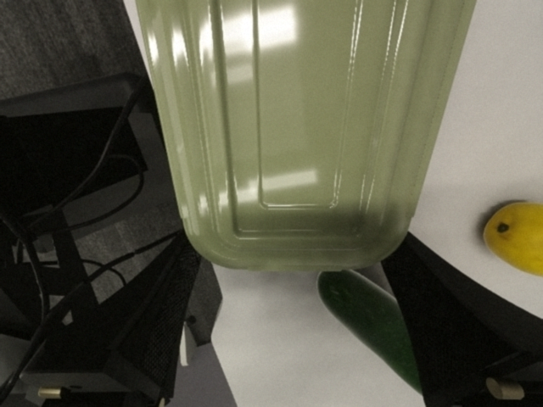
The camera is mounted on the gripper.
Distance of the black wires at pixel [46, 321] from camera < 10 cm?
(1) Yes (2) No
2
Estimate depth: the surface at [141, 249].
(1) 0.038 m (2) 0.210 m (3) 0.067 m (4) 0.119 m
2
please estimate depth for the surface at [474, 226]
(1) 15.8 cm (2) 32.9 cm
1
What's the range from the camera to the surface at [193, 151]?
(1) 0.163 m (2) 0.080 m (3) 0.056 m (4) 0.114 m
2
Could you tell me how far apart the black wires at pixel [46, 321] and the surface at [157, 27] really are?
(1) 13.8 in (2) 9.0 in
2
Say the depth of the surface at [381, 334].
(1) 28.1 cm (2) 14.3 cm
2
